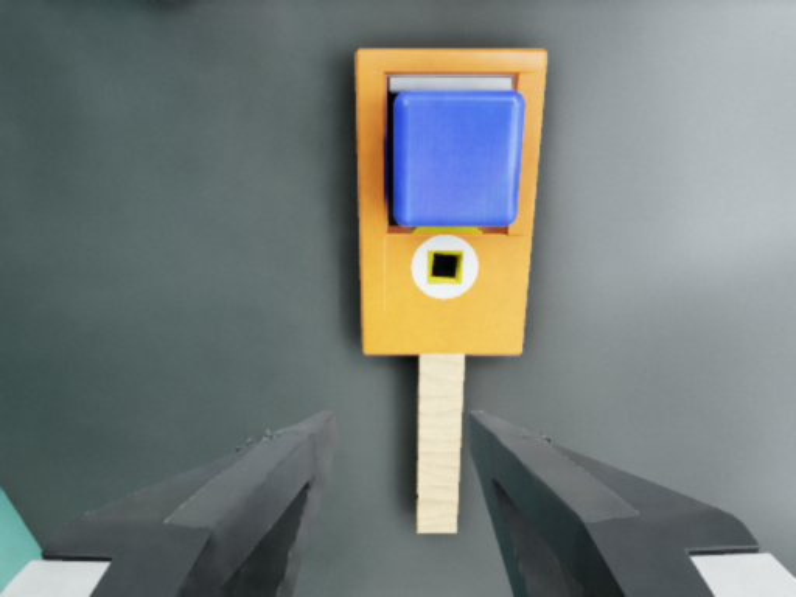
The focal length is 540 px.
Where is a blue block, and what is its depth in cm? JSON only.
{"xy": [482, 139], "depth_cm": 16.1}
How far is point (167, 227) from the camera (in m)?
0.212
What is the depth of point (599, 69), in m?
0.192
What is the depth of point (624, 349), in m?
0.229
